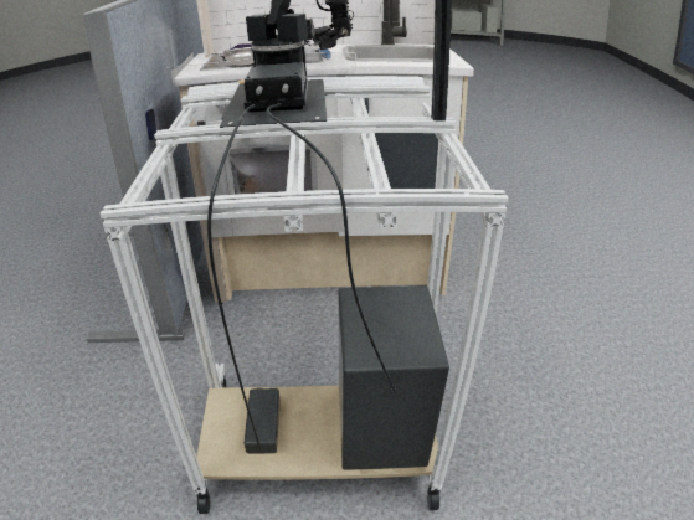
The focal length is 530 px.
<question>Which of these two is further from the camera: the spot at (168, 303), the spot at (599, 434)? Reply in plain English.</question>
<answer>Of the spot at (168, 303) and the spot at (599, 434), the one with the larger depth is the spot at (168, 303).</answer>
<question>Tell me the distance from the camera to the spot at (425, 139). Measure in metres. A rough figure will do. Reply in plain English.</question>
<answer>The camera is separated from the spot at (425, 139) by 1.2 m.</answer>
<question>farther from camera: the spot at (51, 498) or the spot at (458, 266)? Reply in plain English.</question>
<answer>Between the spot at (51, 498) and the spot at (458, 266), the one lying at greater depth is the spot at (458, 266).</answer>
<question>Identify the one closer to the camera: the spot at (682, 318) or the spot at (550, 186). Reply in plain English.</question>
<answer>Looking at the spot at (682, 318) and the spot at (550, 186), the camera sits closer to the spot at (682, 318).</answer>
